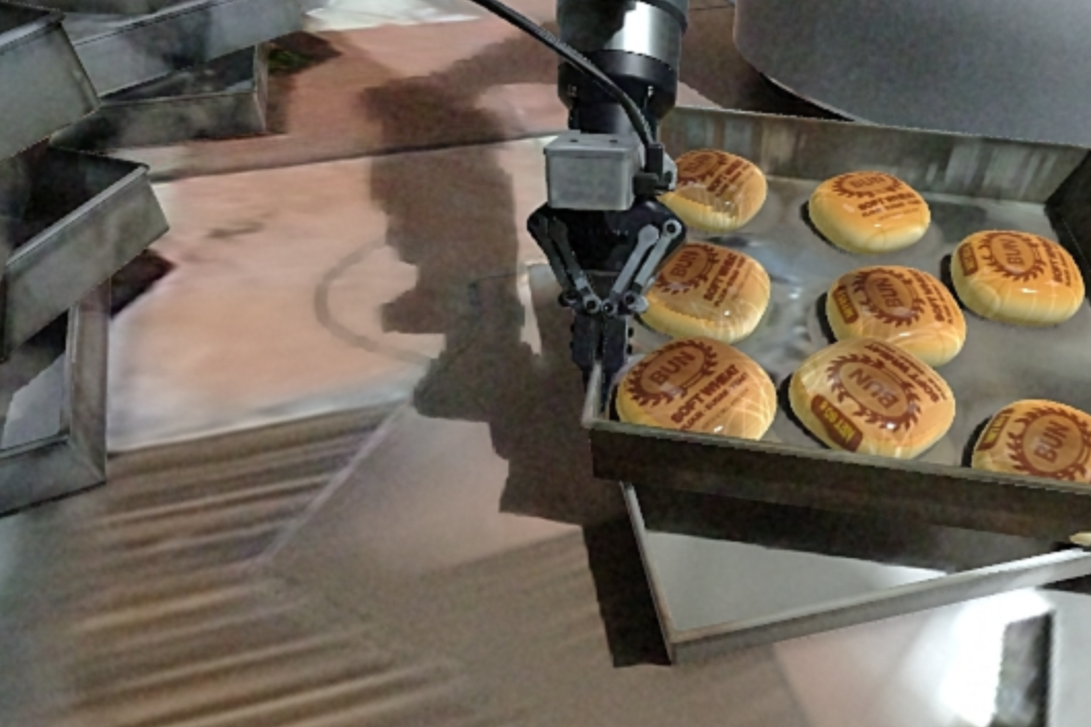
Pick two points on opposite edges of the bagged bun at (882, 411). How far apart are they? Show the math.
Physical size ≈ 9.1 cm
Edges: (821, 350), (921, 450)
Size in the image = sqrt((921 - 821)^2 + (450 - 350)^2) = 141 px
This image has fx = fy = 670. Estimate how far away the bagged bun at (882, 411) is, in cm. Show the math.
Distance = focal length * physical size / size in the image = 670 * 9.1 / 141 = 43.2 cm
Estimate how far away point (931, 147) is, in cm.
61.9
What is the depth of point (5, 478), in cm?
45.3
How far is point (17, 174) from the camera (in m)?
0.51
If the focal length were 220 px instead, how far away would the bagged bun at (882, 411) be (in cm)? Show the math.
Distance = focal length * physical size / size in the image = 220 * 9.1 / 141 = 14.2 cm
